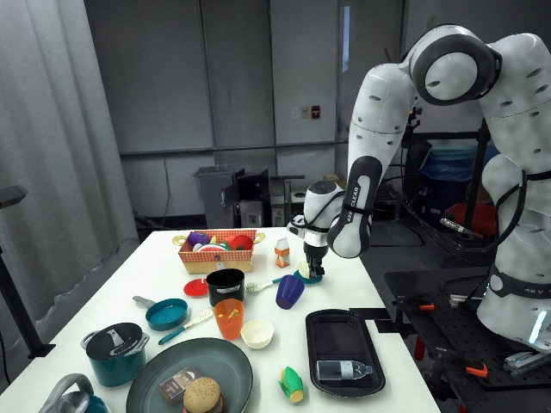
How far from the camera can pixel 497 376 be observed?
61.3 cm

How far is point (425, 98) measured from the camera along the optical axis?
1.625 feet

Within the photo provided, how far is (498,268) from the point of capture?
0.671 metres

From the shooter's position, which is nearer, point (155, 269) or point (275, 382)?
point (275, 382)

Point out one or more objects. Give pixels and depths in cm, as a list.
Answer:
- teal pot (124, 373): 65.4 cm
- toy water bottle (359, 370): 64.2 cm
- teal toy kettle (78, 379): 54.9 cm
- black tray (325, 342): 75.7 cm
- teal frying pan (170, 312): 88.5 cm

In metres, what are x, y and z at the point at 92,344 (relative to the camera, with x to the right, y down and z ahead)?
(-0.399, 0.301, 0.662)

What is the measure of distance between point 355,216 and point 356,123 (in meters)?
0.196

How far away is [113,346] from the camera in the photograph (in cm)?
65.2

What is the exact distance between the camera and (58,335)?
0.815 m

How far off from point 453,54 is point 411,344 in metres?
1.733

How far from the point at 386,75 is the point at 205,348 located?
0.713m

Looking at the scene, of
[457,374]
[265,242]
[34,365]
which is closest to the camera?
[457,374]

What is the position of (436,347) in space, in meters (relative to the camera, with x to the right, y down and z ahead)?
(0.346, 0.302, 0.650)

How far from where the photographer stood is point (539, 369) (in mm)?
622

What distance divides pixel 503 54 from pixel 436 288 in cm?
66.9

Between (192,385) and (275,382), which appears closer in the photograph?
(192,385)

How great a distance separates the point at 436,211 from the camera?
731 mm

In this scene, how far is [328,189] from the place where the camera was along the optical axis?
0.751m
